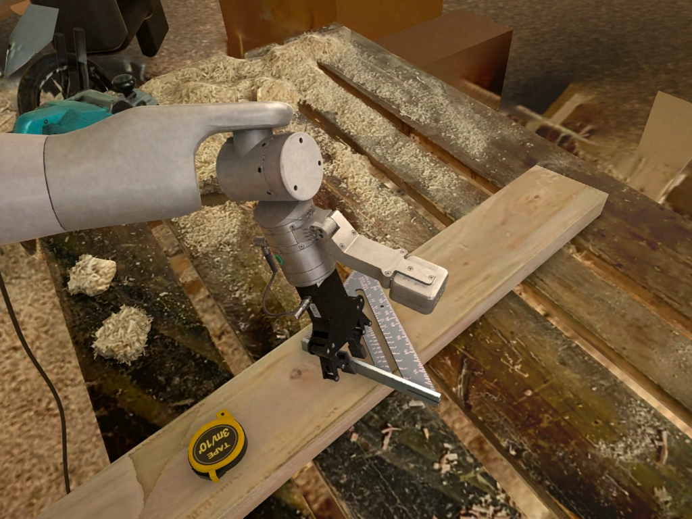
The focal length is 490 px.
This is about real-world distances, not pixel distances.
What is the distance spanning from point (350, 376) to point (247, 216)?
0.40 m

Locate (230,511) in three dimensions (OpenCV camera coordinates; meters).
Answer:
(-0.120, 0.261, 0.507)

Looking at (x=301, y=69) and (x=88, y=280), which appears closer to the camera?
(x=88, y=280)

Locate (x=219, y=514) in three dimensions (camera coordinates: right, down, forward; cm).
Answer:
(-12.8, 26.0, 50.0)

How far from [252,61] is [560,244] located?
868mm

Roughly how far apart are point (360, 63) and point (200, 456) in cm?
103.1

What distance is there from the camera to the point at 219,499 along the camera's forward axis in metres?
0.51

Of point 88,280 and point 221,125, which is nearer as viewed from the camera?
point 221,125

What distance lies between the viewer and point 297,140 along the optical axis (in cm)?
41.3

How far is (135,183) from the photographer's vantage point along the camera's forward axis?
1.241 ft

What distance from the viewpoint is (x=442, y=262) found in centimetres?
71.5

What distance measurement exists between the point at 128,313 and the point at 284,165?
43.3cm

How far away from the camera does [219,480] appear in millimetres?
518

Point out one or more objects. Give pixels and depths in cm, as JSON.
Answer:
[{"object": "grey metal speed square", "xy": [418, 388], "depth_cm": 55.9}]

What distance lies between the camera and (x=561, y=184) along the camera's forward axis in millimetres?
818

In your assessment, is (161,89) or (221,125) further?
(161,89)

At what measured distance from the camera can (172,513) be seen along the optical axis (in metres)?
0.50

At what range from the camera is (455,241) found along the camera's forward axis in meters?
0.74
